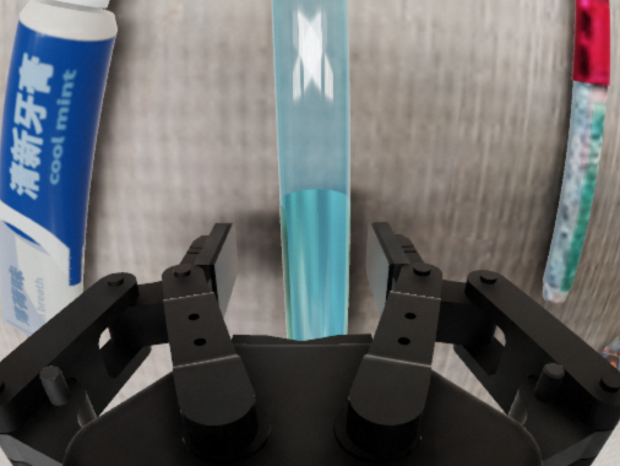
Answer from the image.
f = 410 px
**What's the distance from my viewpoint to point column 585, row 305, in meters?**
That's 0.192 m.

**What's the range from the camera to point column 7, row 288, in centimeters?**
16.3 cm.

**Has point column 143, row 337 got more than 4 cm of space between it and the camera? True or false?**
True

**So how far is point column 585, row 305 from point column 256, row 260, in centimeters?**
17.8 cm or so.

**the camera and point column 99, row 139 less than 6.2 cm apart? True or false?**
False

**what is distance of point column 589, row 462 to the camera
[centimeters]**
About 6.7 cm.

